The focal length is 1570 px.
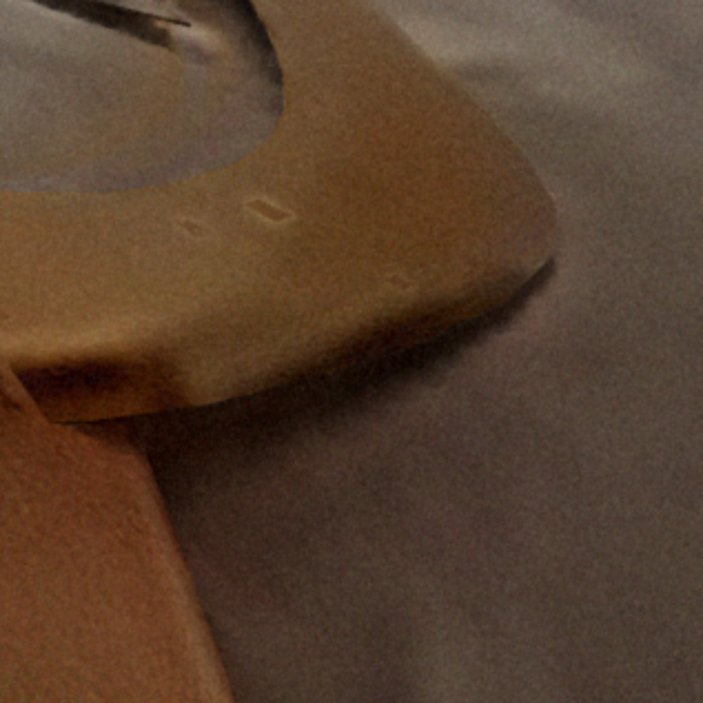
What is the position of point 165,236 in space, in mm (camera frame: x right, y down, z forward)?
(-25, -16, 214)

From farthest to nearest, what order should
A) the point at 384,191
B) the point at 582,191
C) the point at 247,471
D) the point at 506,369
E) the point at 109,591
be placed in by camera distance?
the point at 582,191
the point at 384,191
the point at 506,369
the point at 247,471
the point at 109,591

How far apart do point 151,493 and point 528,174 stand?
10.9 centimetres

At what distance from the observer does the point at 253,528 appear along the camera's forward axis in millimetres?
195

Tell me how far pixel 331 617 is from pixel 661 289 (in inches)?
3.58

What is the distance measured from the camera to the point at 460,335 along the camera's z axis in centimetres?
23.2

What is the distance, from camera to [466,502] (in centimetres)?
20.1

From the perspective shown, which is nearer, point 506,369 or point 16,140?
point 506,369

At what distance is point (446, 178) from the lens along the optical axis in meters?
0.258

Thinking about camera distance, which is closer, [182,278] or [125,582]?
[125,582]

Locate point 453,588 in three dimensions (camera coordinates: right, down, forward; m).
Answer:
(0.012, 0.028, 0.188)

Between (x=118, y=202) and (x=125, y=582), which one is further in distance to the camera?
(x=118, y=202)

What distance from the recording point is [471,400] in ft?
0.719

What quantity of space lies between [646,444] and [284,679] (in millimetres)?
66

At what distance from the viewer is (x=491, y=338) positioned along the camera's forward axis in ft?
0.762

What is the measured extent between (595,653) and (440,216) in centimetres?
8.8

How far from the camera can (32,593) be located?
0.498 feet

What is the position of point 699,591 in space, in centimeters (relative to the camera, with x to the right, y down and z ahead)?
(4.2, 2.9, 19.0)

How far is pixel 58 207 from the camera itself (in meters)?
0.207

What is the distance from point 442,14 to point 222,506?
0.163 metres

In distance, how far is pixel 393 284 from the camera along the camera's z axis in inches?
8.97

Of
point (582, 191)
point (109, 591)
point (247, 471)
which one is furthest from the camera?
point (582, 191)

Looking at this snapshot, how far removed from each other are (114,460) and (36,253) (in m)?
0.031
